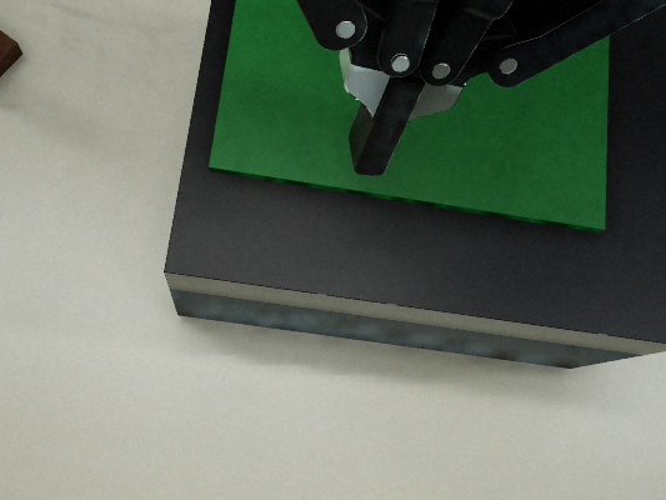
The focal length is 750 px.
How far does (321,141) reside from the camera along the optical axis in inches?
11.55

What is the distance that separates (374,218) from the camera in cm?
29.4

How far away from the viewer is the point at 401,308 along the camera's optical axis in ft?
0.96

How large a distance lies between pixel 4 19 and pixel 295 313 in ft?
0.76

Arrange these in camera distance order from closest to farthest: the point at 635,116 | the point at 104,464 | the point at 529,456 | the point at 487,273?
the point at 487,273
the point at 635,116
the point at 104,464
the point at 529,456

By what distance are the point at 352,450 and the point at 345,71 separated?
22.1 centimetres

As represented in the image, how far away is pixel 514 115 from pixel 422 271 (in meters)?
0.08

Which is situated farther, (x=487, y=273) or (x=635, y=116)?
(x=635, y=116)

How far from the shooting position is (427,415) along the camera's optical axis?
0.39 m

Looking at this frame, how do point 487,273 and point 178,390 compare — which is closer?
point 487,273

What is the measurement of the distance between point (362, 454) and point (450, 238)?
0.14 metres

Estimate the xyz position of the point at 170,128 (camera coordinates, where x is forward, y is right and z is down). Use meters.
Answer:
(0.402, -0.087, -0.065)

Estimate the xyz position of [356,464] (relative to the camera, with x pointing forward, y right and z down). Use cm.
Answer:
(37.5, 1.2, 10.7)

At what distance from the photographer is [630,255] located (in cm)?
30.7

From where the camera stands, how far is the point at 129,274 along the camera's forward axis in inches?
14.98

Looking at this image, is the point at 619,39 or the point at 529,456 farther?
the point at 529,456

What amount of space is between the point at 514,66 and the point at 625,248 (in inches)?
5.06

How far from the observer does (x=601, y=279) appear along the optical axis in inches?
11.93

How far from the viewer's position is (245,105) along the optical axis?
0.958 feet

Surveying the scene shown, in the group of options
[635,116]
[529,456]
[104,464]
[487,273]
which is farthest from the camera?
[529,456]

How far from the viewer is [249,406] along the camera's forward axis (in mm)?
374

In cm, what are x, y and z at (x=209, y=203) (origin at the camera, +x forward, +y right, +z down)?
(28.6, -4.7, -1.8)

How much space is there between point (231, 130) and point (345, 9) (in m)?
0.11
